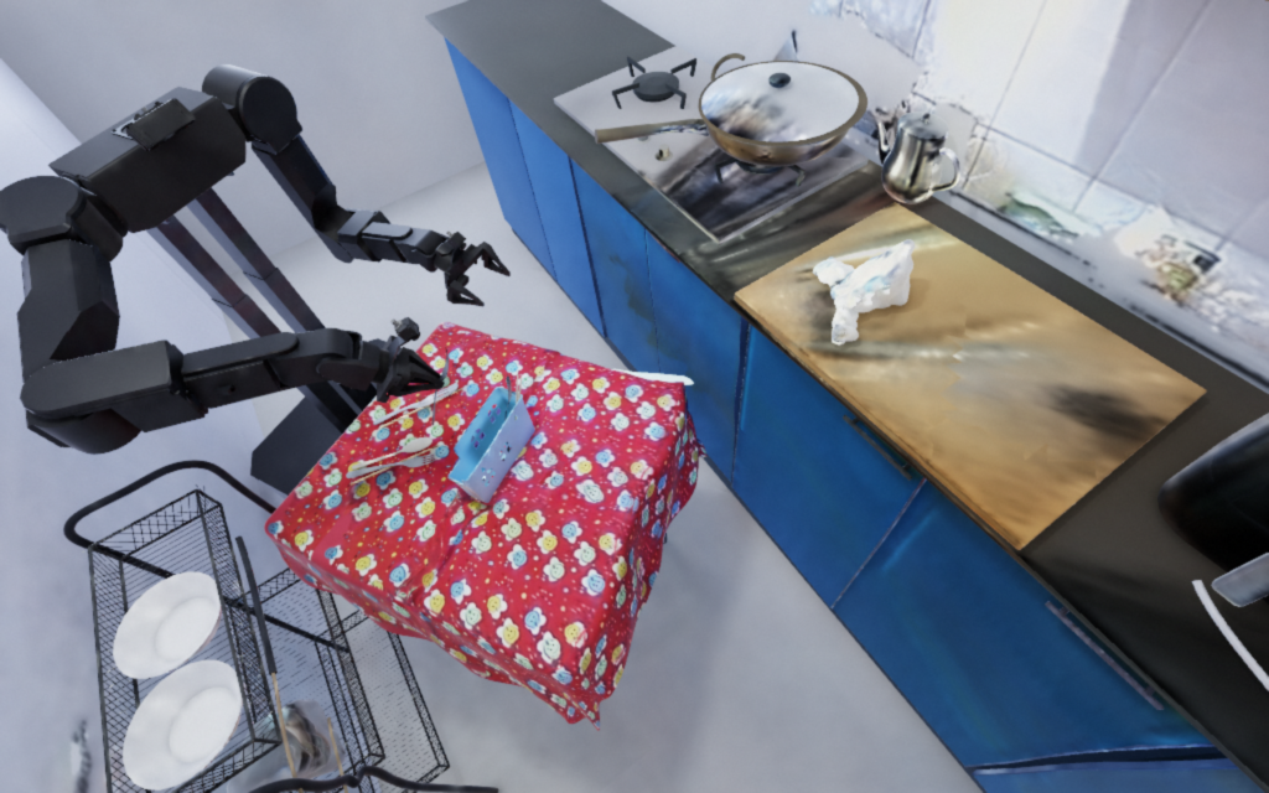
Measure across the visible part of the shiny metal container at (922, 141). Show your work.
Actual size ~ 16.9 cm
Edges: (902, 115), (929, 197)
Size in pixels = sqrt((929 - 902)**2 + (197 - 115)**2) = 86 px
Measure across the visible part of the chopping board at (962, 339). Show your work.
Actual size ~ 59.2 cm
Edges: (841, 232), (1112, 471)
Size in pixels = sqrt((1112 - 841)**2 + (471 - 232)**2) = 361 px
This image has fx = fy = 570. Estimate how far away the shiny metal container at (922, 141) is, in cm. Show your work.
Depth = focal length * actual size / size in pixels = 570 * 16.9 / 86 = 112.0 cm
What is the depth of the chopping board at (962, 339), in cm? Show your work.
Depth = focal length * actual size / size in pixels = 570 * 59.2 / 361 = 93.5 cm
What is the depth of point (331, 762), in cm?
104.0
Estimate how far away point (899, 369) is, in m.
0.93
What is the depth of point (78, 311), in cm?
82.1
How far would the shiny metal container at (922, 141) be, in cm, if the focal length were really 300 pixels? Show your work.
Depth = focal length * actual size / size in pixels = 300 * 16.9 / 86 = 59.0 cm
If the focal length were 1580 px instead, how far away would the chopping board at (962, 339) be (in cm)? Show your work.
Depth = focal length * actual size / size in pixels = 1580 * 59.2 / 361 = 259.1 cm
